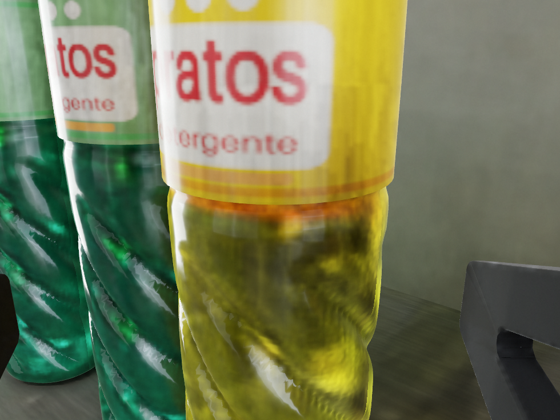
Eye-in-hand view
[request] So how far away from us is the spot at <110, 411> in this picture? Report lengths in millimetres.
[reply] Somewhere near 204 mm.
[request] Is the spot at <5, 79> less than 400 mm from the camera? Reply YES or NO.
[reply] YES
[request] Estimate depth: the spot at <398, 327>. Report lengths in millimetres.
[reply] Around 304 mm.
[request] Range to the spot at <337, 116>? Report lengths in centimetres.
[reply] It's about 9.9 cm away.
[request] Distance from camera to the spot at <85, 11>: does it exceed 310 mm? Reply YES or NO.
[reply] NO
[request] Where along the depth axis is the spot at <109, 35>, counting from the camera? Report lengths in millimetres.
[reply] 144 mm.
